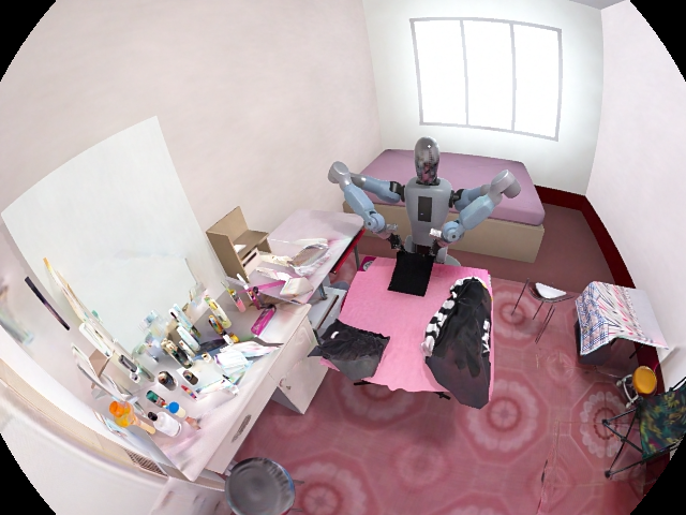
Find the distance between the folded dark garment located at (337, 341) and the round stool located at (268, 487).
0.75m.
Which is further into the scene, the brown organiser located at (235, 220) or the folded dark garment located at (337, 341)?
The brown organiser.
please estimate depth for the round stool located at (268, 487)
0.79m.
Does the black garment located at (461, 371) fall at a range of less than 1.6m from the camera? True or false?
True.
